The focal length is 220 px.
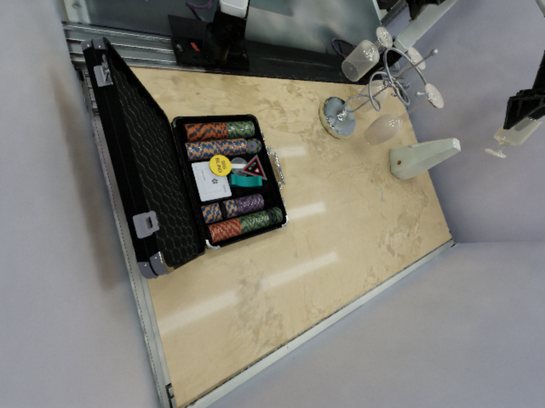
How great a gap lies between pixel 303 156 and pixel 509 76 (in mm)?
771

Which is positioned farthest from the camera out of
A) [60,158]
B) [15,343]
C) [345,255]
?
[345,255]

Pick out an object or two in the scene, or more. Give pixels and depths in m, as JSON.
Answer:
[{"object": "metronome", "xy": [403, 162], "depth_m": 0.795}, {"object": "silver wine glass rack", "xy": [332, 122], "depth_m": 0.713}, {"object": "clear wine glass", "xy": [362, 58], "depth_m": 0.568}]

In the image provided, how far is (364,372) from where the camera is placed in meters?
0.412

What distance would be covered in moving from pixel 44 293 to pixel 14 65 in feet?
0.631

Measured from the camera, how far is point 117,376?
23.9 cm

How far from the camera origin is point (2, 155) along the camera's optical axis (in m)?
0.137

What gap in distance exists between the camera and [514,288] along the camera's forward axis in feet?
1.759

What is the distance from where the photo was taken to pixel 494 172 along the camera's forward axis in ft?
2.695

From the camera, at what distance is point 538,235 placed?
2.490 ft

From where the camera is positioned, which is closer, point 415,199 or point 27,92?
point 27,92

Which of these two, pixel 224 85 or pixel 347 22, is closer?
pixel 224 85

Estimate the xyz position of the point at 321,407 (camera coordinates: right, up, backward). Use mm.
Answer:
(82, -340, -366)

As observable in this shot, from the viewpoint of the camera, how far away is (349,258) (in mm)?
658

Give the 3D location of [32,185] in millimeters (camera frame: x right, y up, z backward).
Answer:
(-179, 14, -164)

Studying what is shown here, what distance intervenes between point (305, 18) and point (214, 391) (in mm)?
1128

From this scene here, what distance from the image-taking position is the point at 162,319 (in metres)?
0.420

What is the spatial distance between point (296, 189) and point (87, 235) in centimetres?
47.1
